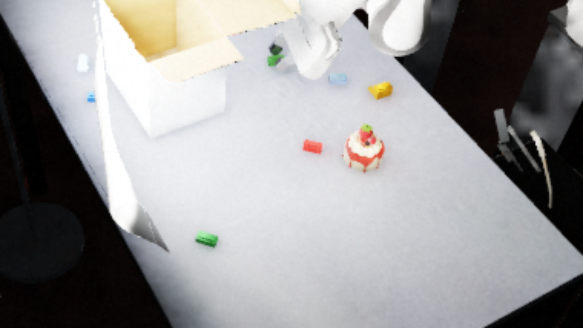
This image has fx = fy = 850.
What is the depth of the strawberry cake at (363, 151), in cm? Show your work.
Real span ≈ 6.9 cm
Opposite edges: (349, 166), (378, 137)
Span in the image = sqrt((378 - 349)^2 + (166 - 137)^2) = 41 px
Depth = focal length * real span / span in the image = 850 * 6.9 / 41 = 143.0 cm
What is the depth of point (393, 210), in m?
1.361
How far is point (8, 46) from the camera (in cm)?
186.5
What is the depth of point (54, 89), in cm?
147.4
